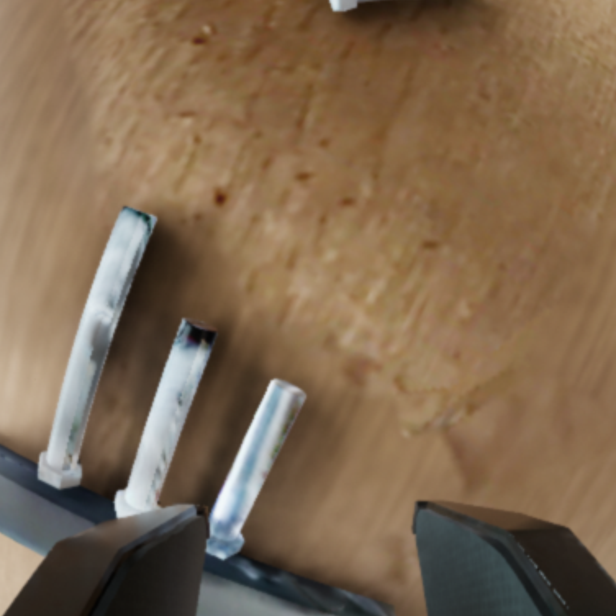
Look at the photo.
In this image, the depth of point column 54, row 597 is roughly twenty-six millimetres.
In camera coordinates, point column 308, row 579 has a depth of ninety-four millimetres.
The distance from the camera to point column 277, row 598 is eighty-three millimetres.
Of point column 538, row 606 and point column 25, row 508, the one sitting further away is point column 25, row 508.
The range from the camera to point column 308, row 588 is ninety millimetres.
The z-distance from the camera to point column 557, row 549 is thirty millimetres.
